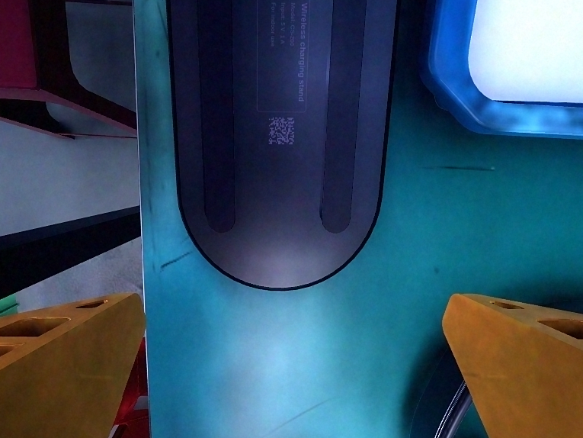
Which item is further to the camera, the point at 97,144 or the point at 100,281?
the point at 100,281

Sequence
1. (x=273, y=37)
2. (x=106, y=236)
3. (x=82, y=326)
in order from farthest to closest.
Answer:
(x=106, y=236) > (x=273, y=37) > (x=82, y=326)

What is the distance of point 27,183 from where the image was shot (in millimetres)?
860

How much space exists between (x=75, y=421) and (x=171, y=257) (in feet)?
0.37

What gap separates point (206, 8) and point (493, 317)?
13.9 cm

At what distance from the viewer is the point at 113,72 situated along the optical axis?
2.732 ft

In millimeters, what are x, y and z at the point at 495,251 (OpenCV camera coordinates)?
(118, 20, 175)

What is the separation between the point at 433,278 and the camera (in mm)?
175

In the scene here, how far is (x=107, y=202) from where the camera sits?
883 mm

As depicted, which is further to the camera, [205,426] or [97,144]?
[97,144]

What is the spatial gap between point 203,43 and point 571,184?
203 mm

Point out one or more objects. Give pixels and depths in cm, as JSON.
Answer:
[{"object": "black strip", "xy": [219, 187], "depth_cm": 12.4}, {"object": "blue tray", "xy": [478, 115], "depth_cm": 12.9}]

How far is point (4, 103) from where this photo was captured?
2.140ft

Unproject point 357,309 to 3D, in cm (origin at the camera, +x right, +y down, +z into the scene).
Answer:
(3.9, 5.6, 17.6)

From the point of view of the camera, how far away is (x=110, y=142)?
858 millimetres

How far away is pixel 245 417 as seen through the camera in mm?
183

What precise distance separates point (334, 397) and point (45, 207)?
1076 mm

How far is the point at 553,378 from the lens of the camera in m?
0.06
